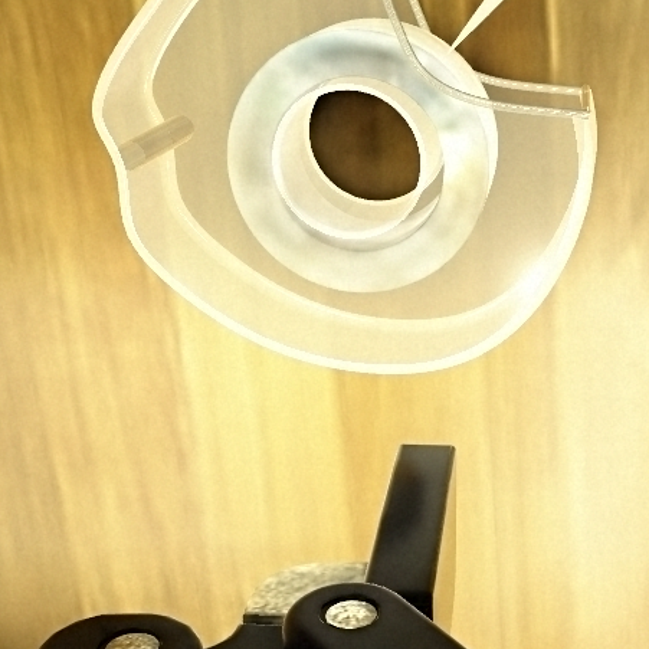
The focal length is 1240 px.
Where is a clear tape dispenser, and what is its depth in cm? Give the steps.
Location: (301, 245)
Endpoints: (115, 166), (594, 166)
Size in pixels = 594 - 115 = 479 px
Actual size ≈ 7.0 cm
Distance = focal length * actual size / size in pixels = 1240 * 7.0 / 479 = 18.1 cm
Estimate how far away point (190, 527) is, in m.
0.230
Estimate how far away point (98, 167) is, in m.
0.208
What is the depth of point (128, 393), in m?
0.222
